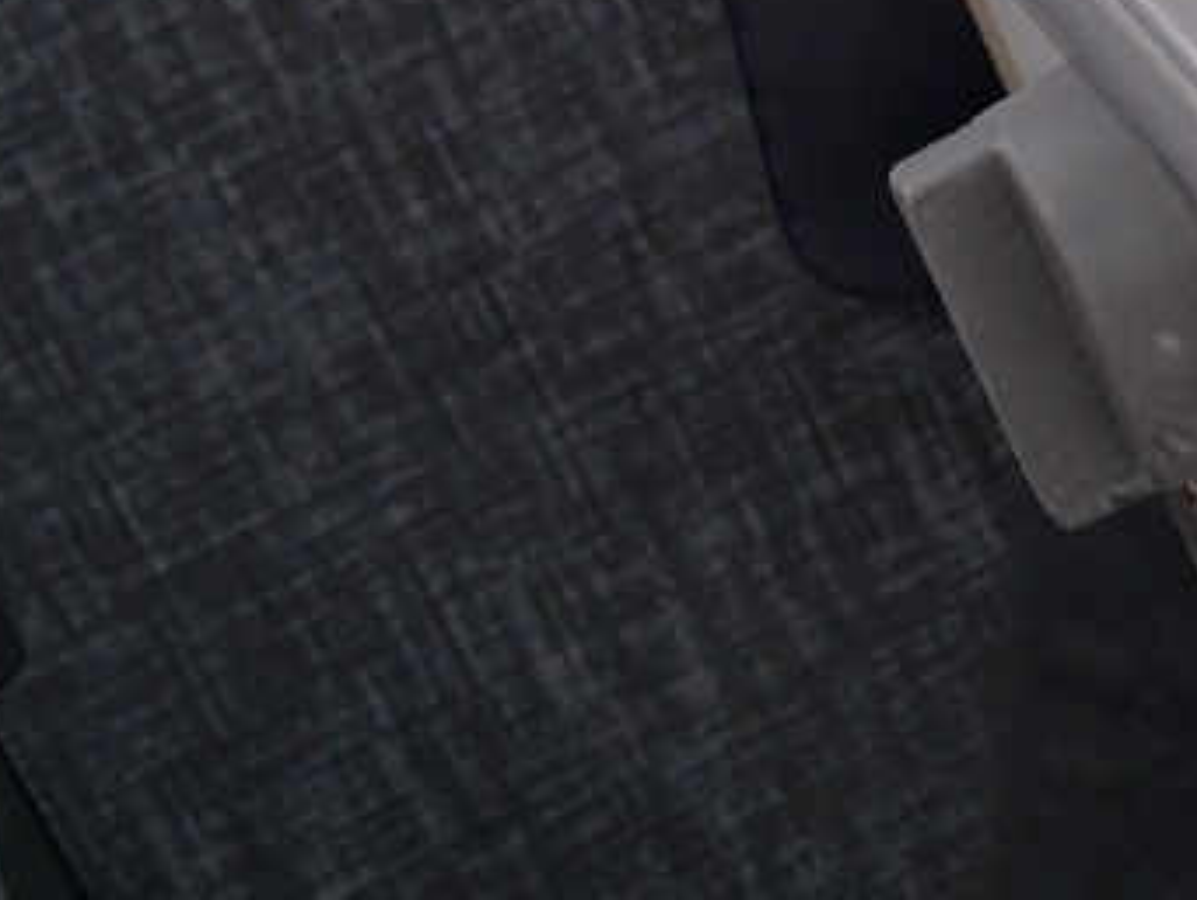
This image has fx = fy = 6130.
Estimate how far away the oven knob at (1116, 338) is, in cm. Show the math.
Actual size ≈ 3.8 cm
Endpoints: (1004, 101), (1184, 482)
Apparent size = √((1184 - 1004)² + (482 - 101)²) = 421 px
Depth = focal length · actual size / apparent size = 6130 · 3.8 / 421 = 55.3 cm
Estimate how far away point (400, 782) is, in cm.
76.7
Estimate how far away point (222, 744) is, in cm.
75.8
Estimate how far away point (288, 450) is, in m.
0.746
